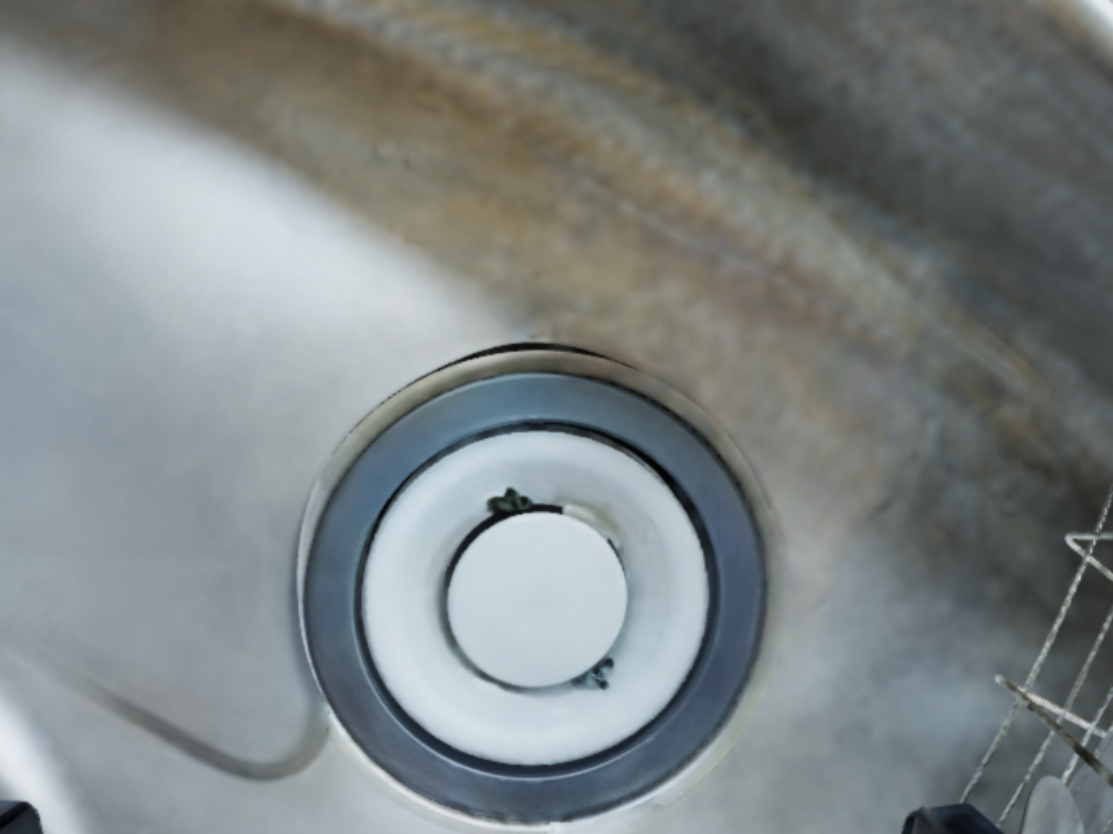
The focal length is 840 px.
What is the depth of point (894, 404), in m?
0.305
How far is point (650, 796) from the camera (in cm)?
34.3
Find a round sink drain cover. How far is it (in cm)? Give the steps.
Pixel: (497, 599)
Endpoints: (410, 719), (656, 473)
Size in pixels = sqrt((656 - 410)**2 + (719 - 473)**2) = 348 px
Physical size ~ 14.4 cm
Depth = focal length * physical size / size in pixels = 840 * 14.4 / 348 = 34.8 cm
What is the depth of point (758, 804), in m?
0.341
